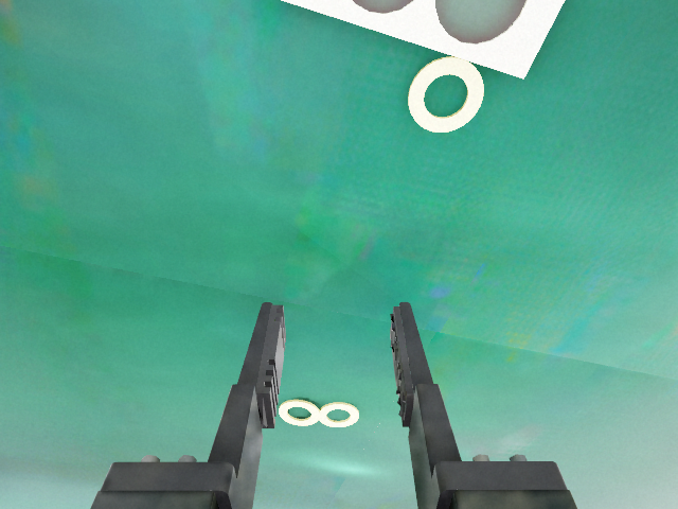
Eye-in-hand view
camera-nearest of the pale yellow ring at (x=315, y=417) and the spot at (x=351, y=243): The spot at (x=351, y=243)
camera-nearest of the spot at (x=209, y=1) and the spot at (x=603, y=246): The spot at (x=209, y=1)
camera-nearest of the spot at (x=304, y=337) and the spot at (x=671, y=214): The spot at (x=671, y=214)
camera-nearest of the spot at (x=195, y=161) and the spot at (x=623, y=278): The spot at (x=195, y=161)
